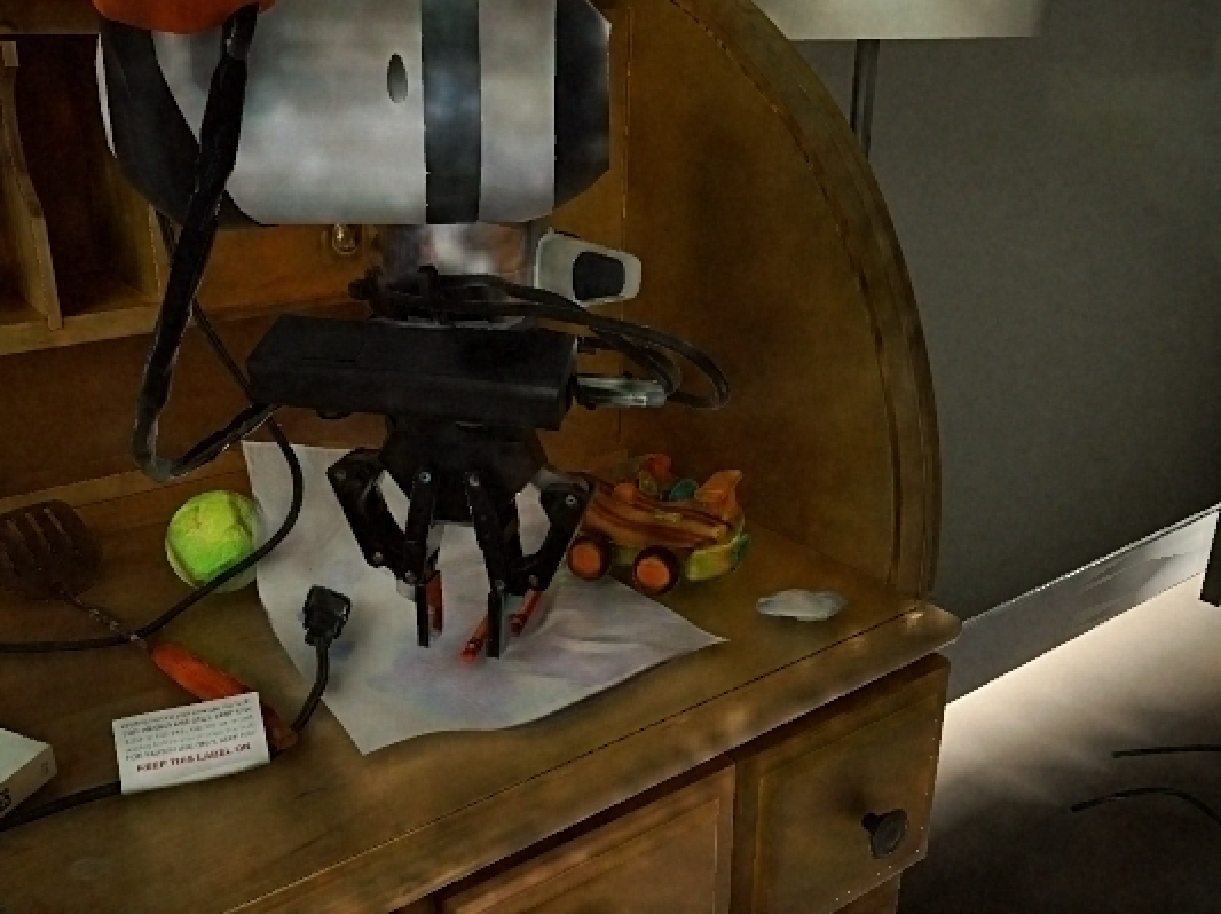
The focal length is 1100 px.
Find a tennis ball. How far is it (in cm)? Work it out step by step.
Pixel: (223, 530)
Opposite edges: (169, 560), (253, 504)
Span in pixels = √((253 - 169)² + (560 - 504)²) = 101 px
Actual span ≈ 5.8 cm
Depth = focal length × actual span / span in pixels = 1100 × 5.8 / 101 = 63.2 cm
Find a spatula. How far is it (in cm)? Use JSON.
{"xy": [179, 660], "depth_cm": 57.5}
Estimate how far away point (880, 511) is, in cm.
66.9
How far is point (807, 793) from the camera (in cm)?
60.1
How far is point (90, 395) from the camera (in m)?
0.824
